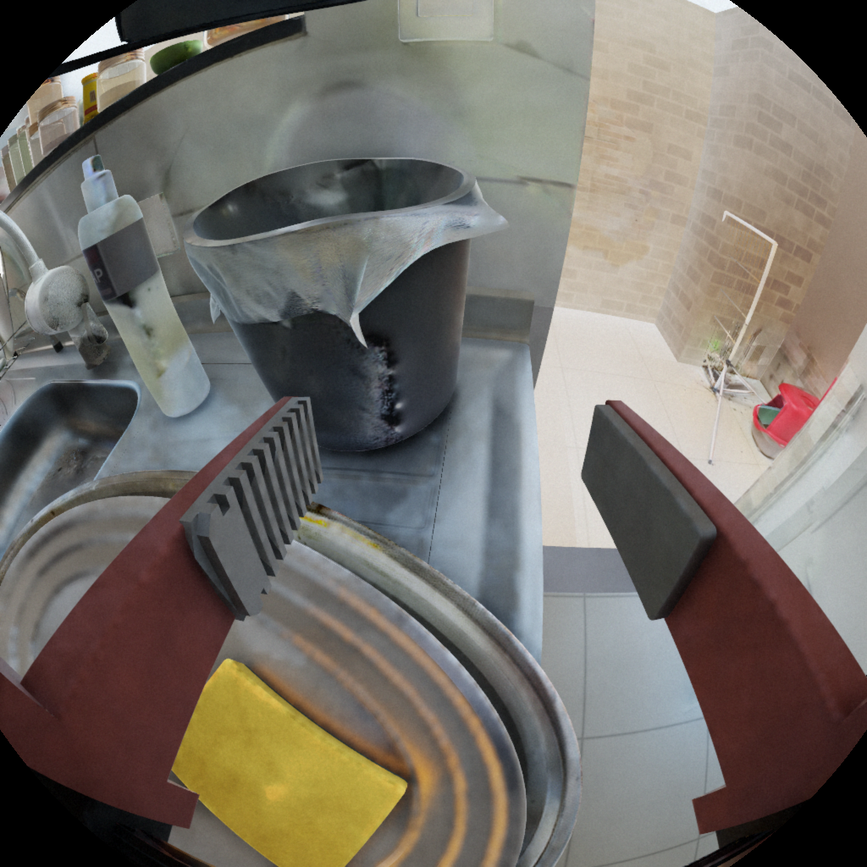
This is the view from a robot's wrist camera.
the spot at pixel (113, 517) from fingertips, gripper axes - left: 25.2 centimetres, down: 11.1 centimetres, forward: 7.0 centimetres
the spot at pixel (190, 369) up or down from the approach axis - down
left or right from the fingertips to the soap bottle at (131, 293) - left
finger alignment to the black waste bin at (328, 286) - left: 5.3 centimetres, up: 2.7 centimetres
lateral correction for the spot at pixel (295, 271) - left
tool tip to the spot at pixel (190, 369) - 31.8 centimetres
